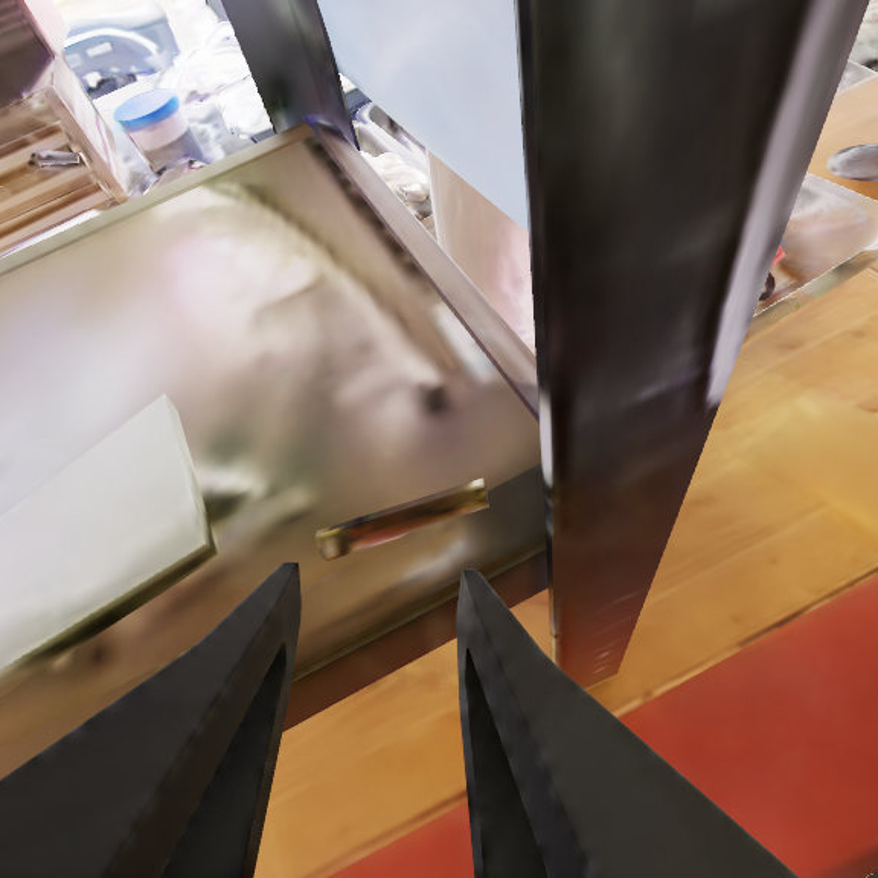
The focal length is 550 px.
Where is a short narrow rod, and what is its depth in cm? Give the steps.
Location: (352, 538)
Edge pixels: (317, 547), (486, 493)
Span in pixels = sqrt((486 - 317)^2 + (547 - 493)^2) = 177 px
True span ≈ 5.0 cm
Depth = focal length * true span / span in pixels = 550 * 5.0 / 177 = 15.5 cm
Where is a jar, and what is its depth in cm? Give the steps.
Location: (169, 128)
Edge pixels: (140, 94), (171, 165)
Span in pixels = sqrt((171 - 140)^2 + (165 - 94)^2) = 77 px
True span ≈ 13.7 cm
Depth = focal length * true span / span in pixels = 550 * 13.7 / 77 = 97.9 cm
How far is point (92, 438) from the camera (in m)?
0.211
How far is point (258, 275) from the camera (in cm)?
24.8
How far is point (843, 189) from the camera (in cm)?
42.3
